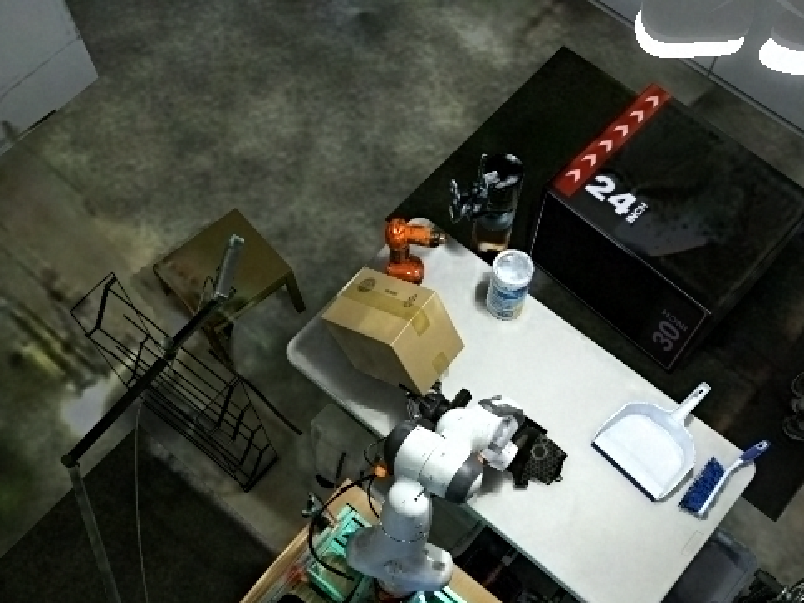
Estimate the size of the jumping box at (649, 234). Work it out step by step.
Physical size ≈ 79.4 cm
Edges: (589, 308), (729, 136)
Apparent size = sqrt((729 - 589)^2 + (308 - 136)^2) = 222 px
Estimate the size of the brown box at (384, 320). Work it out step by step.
Physical size ≈ 34.0 cm
Edges: (345, 288), (444, 369)
Apparent size = sqrt((444 - 345)^2 + (369 - 288)^2) = 128 px
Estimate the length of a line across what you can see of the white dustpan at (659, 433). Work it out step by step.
Physical size ≈ 34.1 cm
Edges: (620, 473), (708, 385)
Apparent size = sqrt((708 - 620)^2 + (473 - 385)^2) = 124 px
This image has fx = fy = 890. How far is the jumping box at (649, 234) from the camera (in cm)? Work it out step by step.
Distance = focal length * physical size / apparent size = 890 * 79.4 / 222 = 318.3 cm
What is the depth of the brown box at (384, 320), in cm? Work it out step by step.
Distance = focal length * physical size / apparent size = 890 * 34.0 / 128 = 236.4 cm
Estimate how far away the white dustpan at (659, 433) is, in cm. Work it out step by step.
Distance = focal length * physical size / apparent size = 890 * 34.1 / 124 = 244.8 cm
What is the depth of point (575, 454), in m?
2.40
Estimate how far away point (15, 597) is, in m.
3.07
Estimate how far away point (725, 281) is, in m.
3.00
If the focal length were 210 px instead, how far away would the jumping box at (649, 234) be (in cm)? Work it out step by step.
Distance = focal length * physical size / apparent size = 210 * 79.4 / 222 = 75.1 cm
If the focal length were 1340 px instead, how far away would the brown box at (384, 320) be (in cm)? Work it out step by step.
Distance = focal length * physical size / apparent size = 1340 * 34.0 / 128 = 355.9 cm
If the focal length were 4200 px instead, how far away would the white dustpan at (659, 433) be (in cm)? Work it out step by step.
Distance = focal length * physical size / apparent size = 4200 * 34.1 / 124 = 1155.0 cm
